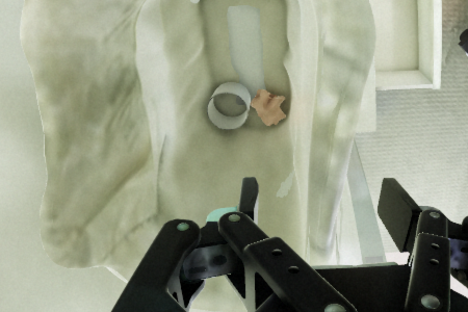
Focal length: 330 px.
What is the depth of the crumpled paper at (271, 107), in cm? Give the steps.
Actual size ≈ 4.9 cm
Edges: (258, 89), (281, 119)
Size in the image = √((281 − 258)² + (119 − 89)²) = 38 px
Depth = focal length × actual size / size in the image = 330 × 4.9 / 38 = 42.6 cm
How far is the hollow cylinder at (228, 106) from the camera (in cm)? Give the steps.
Actual size ≈ 6.3 cm
Edges: (228, 82), (228, 130)
Size in the image = 130 − 82 = 48 px
Depth = focal length × actual size / size in the image = 330 × 6.3 / 48 = 43.3 cm
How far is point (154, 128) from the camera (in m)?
0.280
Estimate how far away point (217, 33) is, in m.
0.395
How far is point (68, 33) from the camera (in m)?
0.161
